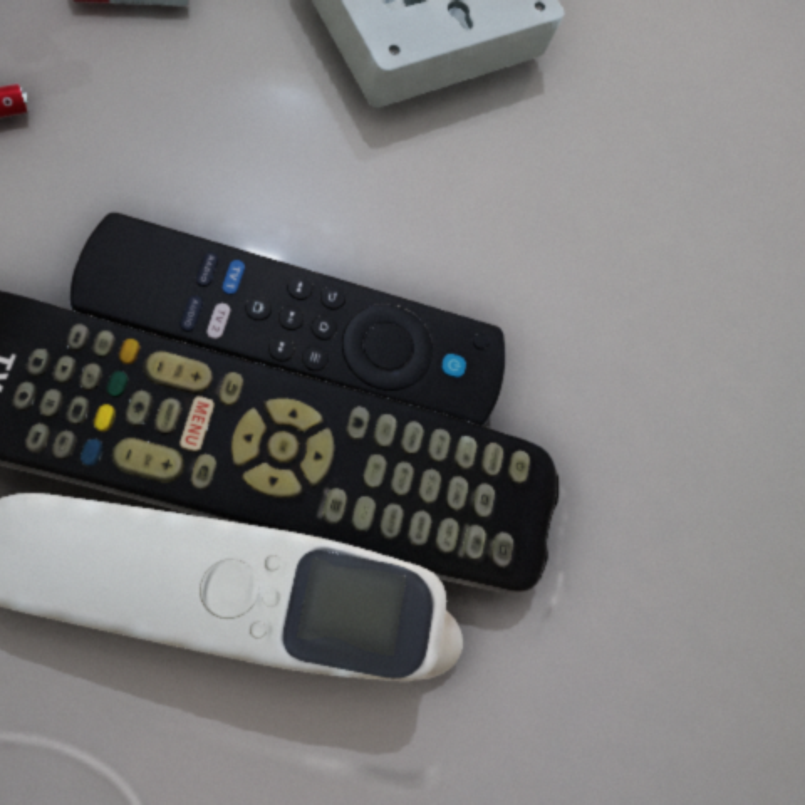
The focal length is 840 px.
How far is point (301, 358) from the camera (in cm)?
27.1
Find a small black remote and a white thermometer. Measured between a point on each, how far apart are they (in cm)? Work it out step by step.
Small black remote: at (415, 368), depth ≈ 27.6 cm
White thermometer: at (403, 636), depth ≈ 23.1 cm
Gap in the image plane ≈ 7.6 cm
Depth gap = 27.6 - 23.1 = 4.5 cm
Straight-line distance = √(gap in the image plane² + depth gap²) = √(7.6² + 4.5²) = 8.8 cm
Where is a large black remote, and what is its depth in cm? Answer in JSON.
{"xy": [41, 398], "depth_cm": 25.1}
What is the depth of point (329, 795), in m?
0.248
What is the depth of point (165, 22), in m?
0.325
